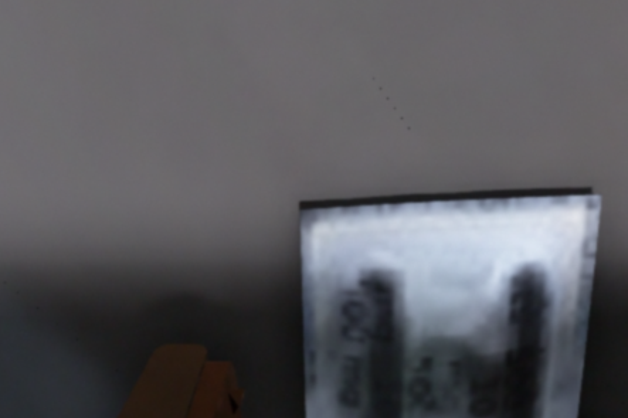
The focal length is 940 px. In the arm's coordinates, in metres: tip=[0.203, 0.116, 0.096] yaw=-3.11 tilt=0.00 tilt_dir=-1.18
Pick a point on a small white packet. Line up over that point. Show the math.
Small white packet: at (444, 347)
Going straight down, the gripper lands at: (467, 370)
Error right in the image ≈ -0.002 m
Error up in the image ≈ 0.002 m
Image right, in the arm's axes = (cos(yaw), sin(yaw)) = (cos(-3.11), sin(-3.11)) = (-1.000, -0.032)
Image up, in the arm's axes = (-sin(yaw), cos(yaw)) = (0.032, -1.000)
Move = error right × image right + error up × image up = -0.002 × (-1.000, -0.032) + 0.002 × (0.032, -1.000) = (0.002, -0.002) m
New position = tip + move = (0.203, 0.116) + (0.002, -0.002) = (0.205, 0.114) m
Distance to move = √(0.002² + (-0.002)²) = 0.003 m
Lined up to begin with (within 0.02 m)? 0.003 < 0.02, so yes
